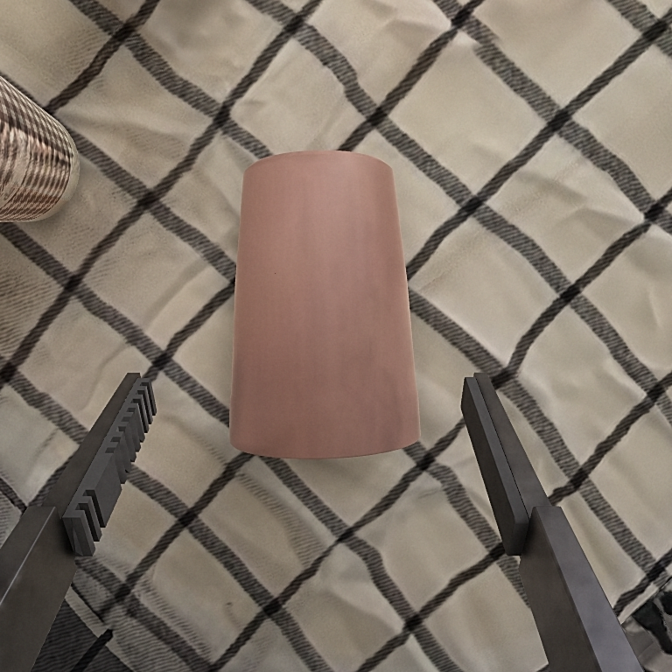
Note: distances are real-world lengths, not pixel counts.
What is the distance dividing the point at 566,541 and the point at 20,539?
0.104m

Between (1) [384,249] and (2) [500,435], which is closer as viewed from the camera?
(2) [500,435]

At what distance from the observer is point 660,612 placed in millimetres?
723

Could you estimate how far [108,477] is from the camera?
0.135m

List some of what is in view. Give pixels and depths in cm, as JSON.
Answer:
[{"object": "pink plastic cup", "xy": [333, 318], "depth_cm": 19.2}]

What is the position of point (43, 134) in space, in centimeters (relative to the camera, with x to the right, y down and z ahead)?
(-11.1, -7.6, 21.7)

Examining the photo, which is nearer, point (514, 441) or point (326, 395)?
point (514, 441)

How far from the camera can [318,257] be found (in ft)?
0.633

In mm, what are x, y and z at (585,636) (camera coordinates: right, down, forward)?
(40, 49, 93)

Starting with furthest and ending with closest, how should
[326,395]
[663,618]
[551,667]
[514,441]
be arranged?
[663,618]
[326,395]
[514,441]
[551,667]

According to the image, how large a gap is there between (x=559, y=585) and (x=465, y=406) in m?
0.066

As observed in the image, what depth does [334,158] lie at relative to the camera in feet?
0.644

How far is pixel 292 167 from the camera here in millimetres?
197

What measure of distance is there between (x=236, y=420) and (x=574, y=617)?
0.135 meters

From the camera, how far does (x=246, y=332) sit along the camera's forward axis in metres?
0.204

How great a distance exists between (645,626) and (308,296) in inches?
30.09

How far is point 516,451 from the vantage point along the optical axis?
13.7cm

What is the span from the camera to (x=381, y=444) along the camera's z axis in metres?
0.196
